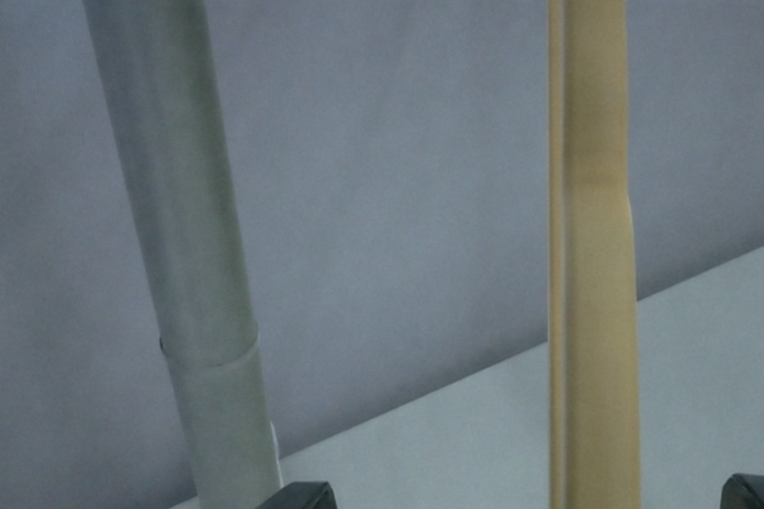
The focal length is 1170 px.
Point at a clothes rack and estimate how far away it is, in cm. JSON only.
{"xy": [238, 452], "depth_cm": 29.4}
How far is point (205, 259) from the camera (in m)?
0.252
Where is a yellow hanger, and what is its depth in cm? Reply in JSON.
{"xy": [594, 213], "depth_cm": 8.7}
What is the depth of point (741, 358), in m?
0.605
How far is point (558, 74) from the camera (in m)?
0.201
